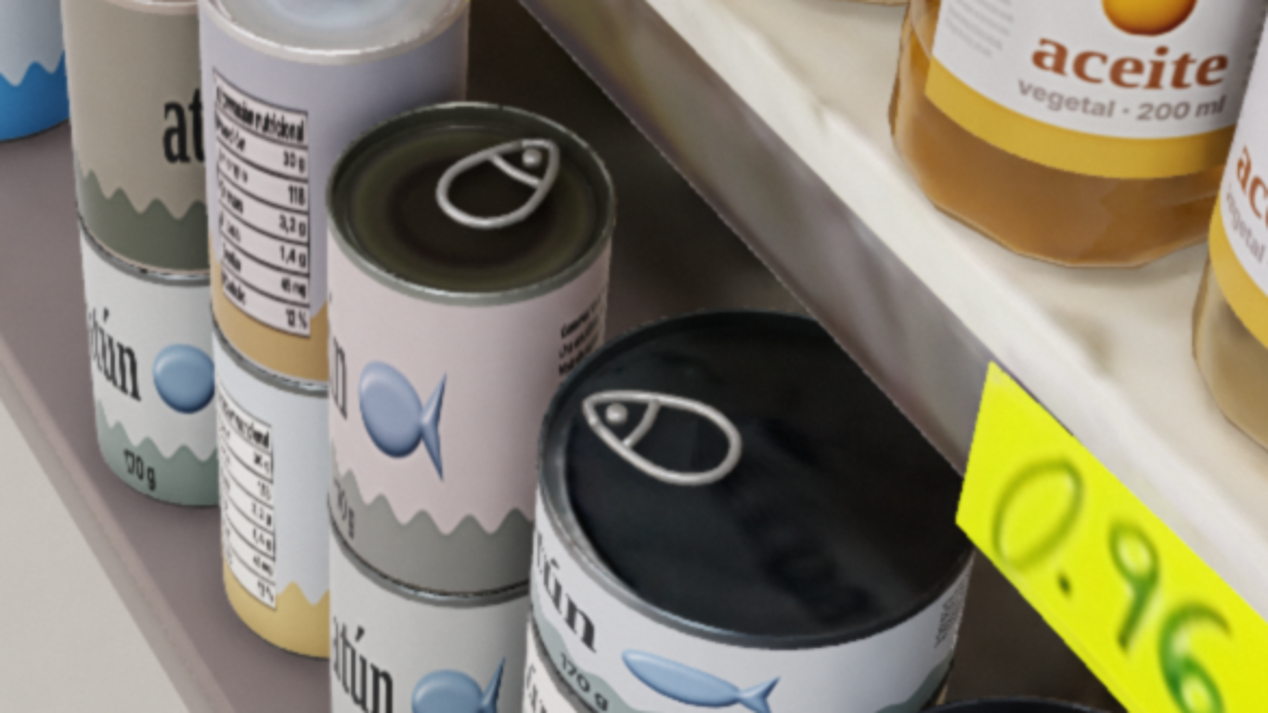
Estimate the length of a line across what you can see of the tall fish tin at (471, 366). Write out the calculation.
True span ≈ 10.8 cm
Edge pixels: (471, 101), (471, 595)
Span in pixels = 595 − 101 = 494 px
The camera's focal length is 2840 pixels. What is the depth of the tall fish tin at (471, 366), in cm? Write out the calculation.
Distance from the camera = focal length × true span ÷ span in pixels = 2840 × 10.8 ÷ 494 = 62.1 cm
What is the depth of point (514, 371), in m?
0.58
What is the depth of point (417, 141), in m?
0.60
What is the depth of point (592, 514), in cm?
51.4
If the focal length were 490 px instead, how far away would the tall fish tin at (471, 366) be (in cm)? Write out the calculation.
Distance from the camera = focal length × true span ÷ span in pixels = 490 × 10.8 ÷ 494 = 10.7 cm
